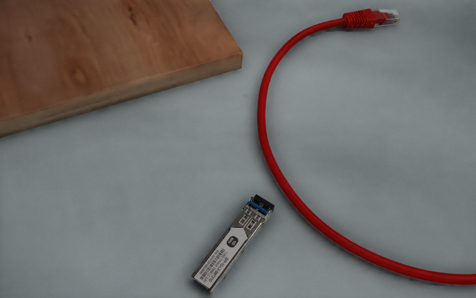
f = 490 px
[request] For a two-finger grasp, how wide is the silver small module near (254, 222)? Answer in a sentence.
[reply] It measures about 0.014 meters.
[request] Let me know the depth of the red lead plug. Tell me briefly.
[reply] Estimated at 0.371 meters.
[request] Teleop here, how wide is the red lead plug so I can set the jaws? Answer in a sentence.
[reply] That'd be about 0.015 meters.
